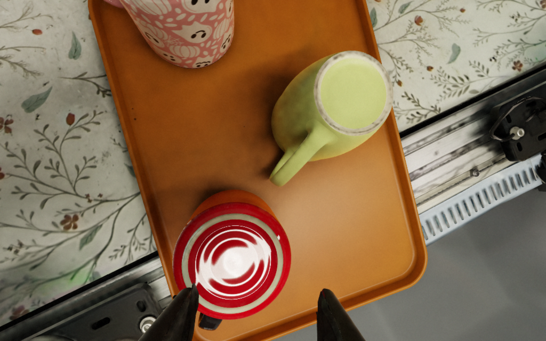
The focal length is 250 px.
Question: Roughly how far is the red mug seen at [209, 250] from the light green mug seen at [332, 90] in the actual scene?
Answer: Just about 5.4 inches.

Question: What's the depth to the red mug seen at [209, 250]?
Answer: It's roughly 6.9 inches from the lens.

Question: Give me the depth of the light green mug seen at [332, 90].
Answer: Its depth is about 6.7 inches.

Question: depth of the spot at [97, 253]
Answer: 9.6 inches.

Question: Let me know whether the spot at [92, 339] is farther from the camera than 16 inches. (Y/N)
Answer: N

